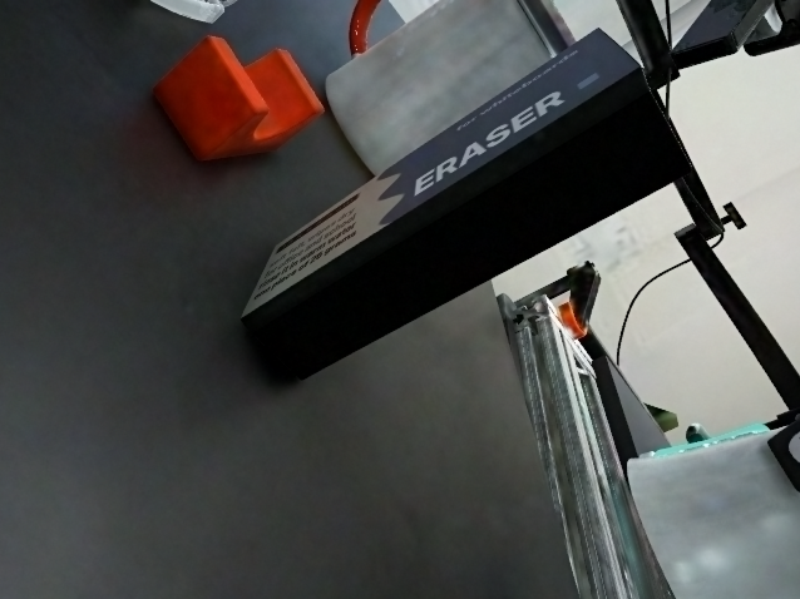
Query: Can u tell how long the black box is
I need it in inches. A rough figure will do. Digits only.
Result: 5
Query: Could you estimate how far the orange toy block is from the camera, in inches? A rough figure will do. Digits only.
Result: 8
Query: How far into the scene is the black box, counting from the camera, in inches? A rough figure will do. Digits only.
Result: 6
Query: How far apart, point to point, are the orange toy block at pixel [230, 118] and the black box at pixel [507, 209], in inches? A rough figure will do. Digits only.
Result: 4
